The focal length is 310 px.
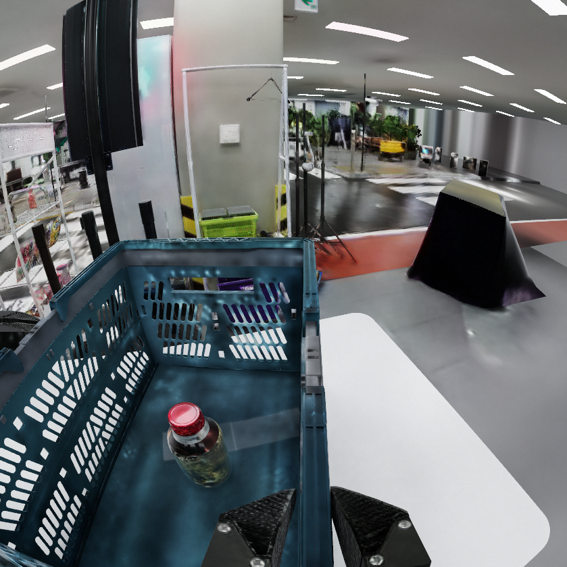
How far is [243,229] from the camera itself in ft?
5.774

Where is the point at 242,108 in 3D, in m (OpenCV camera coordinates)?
(-0.263, -1.073, 1.686)

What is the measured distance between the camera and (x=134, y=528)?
272mm

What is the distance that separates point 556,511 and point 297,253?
4.837 feet

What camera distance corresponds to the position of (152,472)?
350 mm

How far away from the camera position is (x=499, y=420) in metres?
1.139

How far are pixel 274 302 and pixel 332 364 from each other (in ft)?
0.591

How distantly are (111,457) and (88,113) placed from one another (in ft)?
3.723

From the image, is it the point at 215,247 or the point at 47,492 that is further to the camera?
the point at 215,247

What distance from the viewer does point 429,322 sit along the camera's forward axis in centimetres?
188.4

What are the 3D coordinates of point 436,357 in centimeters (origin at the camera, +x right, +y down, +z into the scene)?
(86.8, 43.1, 158.6)

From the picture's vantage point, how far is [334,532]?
284 millimetres

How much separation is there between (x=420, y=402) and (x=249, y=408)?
279 mm

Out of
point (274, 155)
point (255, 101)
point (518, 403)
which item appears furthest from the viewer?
point (274, 155)

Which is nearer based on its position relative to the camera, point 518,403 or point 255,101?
point 518,403

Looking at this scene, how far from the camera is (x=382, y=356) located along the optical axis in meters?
0.557

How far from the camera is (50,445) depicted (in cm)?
24.1
